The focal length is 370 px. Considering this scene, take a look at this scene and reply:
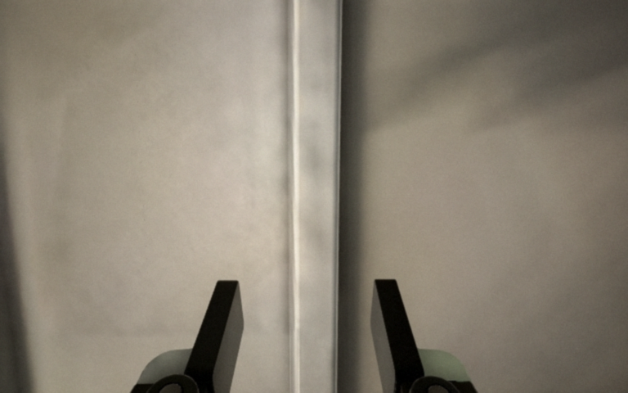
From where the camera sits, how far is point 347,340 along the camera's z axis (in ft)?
0.665

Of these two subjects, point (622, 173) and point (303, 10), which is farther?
point (622, 173)

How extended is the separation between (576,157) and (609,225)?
4.1 centimetres

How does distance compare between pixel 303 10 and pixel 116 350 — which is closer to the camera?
pixel 303 10

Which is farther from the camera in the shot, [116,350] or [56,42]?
[116,350]

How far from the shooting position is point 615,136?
188mm

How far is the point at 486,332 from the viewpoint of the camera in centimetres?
20.2

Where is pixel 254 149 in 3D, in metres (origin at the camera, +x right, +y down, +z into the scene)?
(-0.030, -0.024, 0.185)

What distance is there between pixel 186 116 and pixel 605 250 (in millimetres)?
229

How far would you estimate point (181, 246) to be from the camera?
192mm

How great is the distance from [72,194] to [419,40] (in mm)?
191

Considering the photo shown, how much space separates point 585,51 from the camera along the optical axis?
182 mm

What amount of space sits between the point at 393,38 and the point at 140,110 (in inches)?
5.12

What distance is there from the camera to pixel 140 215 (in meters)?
0.190

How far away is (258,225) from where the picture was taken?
0.625 ft

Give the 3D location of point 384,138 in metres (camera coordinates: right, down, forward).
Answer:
(0.036, -0.029, 0.188)

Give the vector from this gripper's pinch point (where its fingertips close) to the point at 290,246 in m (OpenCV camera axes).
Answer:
(-0.010, -0.009, 0.061)

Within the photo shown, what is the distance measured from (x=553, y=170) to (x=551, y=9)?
0.259ft

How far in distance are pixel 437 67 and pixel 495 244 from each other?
0.317 feet

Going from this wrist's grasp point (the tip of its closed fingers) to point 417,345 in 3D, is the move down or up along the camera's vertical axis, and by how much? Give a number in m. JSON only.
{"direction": "down", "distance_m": 0.047}

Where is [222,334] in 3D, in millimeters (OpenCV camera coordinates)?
(-25, 38, 101)

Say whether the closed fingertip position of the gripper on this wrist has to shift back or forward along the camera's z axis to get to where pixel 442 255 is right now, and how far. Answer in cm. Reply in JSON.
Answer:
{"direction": "forward", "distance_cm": 6.6}

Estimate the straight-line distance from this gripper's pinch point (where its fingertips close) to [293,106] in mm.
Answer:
90

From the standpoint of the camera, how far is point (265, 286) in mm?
195

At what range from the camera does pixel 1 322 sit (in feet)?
0.634
